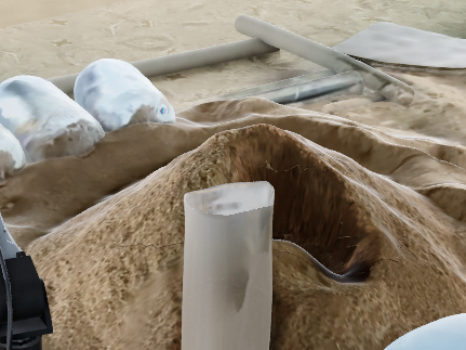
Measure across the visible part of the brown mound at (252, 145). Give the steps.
Physical size: about 6.0 cm
Edge pixels: (251, 125), (255, 167)
Apparent size = sqrt((255 - 251)^2 + (167 - 125)^2) = 42 px
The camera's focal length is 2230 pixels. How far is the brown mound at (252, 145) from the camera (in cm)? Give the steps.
Distance from the camera = focal length * physical size / apparent size = 2230 * 6.0 / 42 = 318.6 cm
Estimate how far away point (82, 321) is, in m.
3.052
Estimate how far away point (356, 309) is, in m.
2.979
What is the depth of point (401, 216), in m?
3.230
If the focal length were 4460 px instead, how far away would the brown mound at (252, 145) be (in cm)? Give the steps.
Distance from the camera = focal length * physical size / apparent size = 4460 * 6.0 / 42 = 637.1 cm
